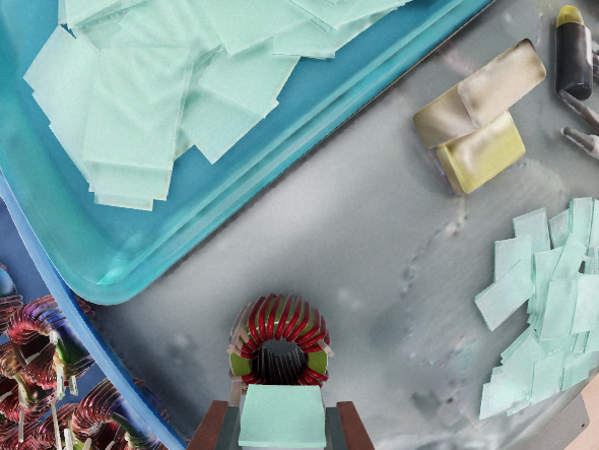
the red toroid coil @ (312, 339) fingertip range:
5.3 cm
